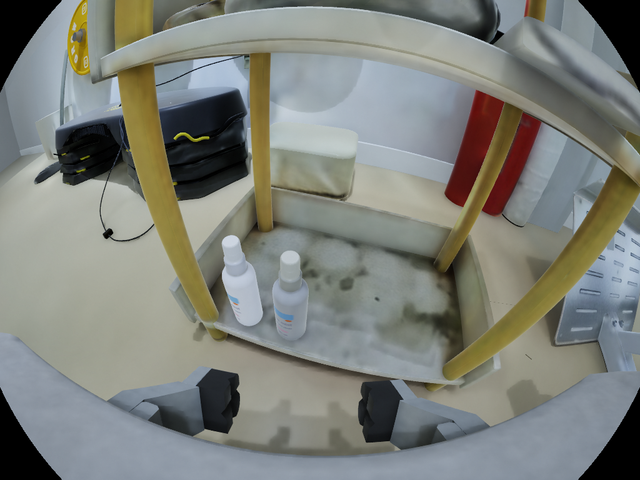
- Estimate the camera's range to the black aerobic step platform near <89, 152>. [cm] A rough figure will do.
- 63 cm
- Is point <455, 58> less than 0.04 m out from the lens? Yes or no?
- no
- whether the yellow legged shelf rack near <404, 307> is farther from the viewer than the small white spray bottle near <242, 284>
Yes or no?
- yes
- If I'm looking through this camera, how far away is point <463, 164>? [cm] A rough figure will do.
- 61 cm
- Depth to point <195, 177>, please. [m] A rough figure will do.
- 0.55 m
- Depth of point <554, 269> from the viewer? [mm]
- 122 mm
